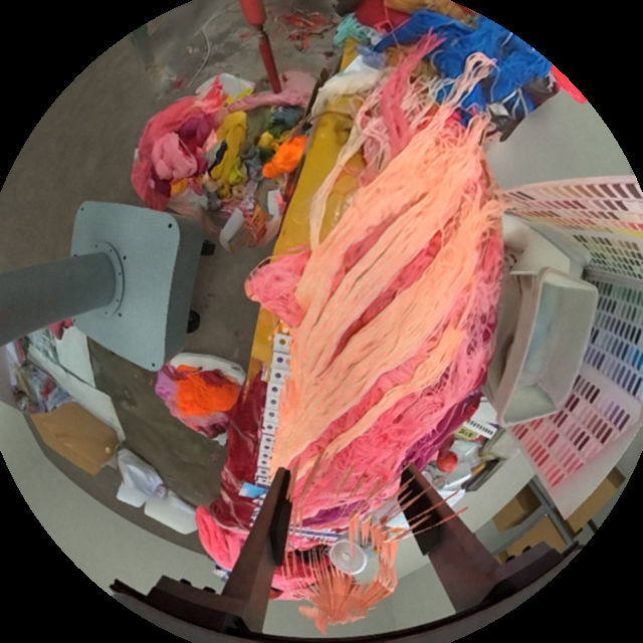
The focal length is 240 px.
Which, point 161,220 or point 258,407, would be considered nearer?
point 258,407

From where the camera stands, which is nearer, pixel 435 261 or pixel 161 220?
pixel 435 261

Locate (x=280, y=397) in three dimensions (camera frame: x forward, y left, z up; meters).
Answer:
(0.352, 0.063, -0.117)

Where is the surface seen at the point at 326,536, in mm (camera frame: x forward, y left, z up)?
(457, -12, -574)

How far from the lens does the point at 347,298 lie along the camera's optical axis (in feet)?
0.972

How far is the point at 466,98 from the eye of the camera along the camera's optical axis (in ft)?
0.573

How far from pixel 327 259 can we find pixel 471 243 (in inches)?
7.34

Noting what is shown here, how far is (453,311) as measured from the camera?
0.794 feet

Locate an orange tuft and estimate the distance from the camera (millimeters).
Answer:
[211, 396], 926 millimeters

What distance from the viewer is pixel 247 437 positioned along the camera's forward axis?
40.0cm

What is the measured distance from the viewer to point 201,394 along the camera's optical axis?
90.4cm

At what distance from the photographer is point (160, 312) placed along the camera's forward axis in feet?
1.893

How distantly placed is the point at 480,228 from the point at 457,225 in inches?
1.47

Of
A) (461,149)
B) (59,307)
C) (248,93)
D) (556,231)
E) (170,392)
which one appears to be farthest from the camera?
(170,392)

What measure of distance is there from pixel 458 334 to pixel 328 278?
17.8 cm

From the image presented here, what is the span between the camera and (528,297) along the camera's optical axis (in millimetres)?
241

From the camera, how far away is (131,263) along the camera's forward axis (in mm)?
534

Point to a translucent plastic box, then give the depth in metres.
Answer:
[562, 324], 0.302 metres

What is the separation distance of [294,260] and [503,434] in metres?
0.596
